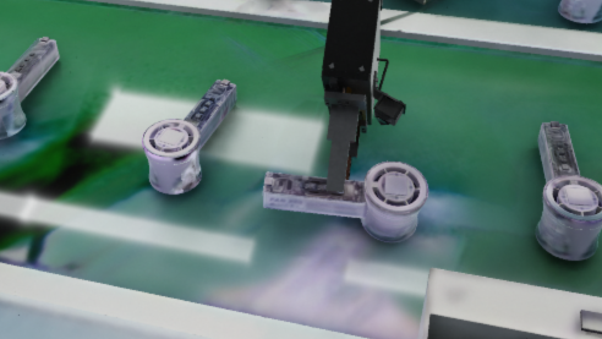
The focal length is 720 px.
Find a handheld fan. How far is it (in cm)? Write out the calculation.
Position in the image: (384, 185)
Opposite edges: (263, 201), (425, 201)
Apparent size = 425 − 263 = 162 px
Actual size ≈ 14.9 cm
Distance = focal length × actual size ÷ apparent size = 720 × 14.9 ÷ 162 = 66.2 cm
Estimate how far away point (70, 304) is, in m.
0.64
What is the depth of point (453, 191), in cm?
71.9
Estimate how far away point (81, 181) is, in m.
0.75
